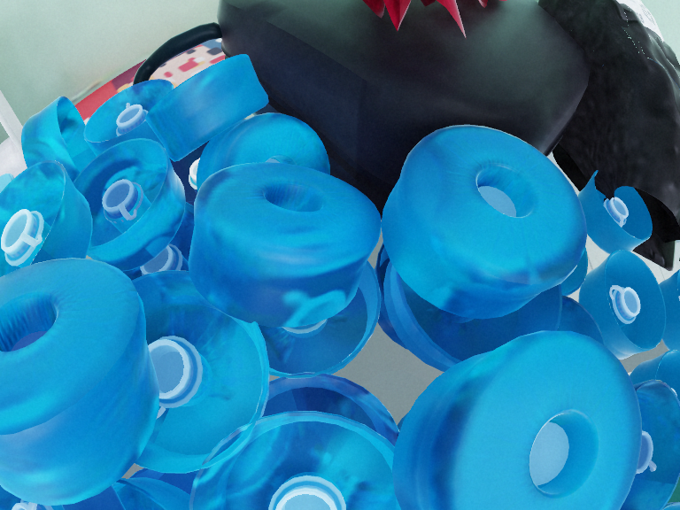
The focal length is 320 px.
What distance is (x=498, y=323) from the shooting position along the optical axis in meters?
0.105

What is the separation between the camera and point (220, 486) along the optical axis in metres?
0.071

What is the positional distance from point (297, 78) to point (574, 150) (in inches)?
7.80

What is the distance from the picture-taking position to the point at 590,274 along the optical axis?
0.447 ft

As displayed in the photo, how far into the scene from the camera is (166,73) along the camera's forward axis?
0.718ft

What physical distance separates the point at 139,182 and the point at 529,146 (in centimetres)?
16.7

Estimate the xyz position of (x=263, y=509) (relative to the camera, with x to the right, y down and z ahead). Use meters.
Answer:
(-0.024, 0.078, 0.073)

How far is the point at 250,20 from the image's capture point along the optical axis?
0.119 m

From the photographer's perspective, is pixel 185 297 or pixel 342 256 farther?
pixel 185 297

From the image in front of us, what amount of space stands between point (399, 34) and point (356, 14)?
0.024 m

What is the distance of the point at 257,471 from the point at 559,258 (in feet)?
0.339

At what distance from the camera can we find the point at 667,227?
0.509 ft

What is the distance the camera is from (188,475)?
3.74 inches

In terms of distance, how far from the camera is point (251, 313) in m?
0.078

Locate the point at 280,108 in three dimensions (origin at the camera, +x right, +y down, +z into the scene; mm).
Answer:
(-30, -74, 147)

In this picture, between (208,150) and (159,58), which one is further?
(159,58)

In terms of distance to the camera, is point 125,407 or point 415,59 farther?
point 415,59
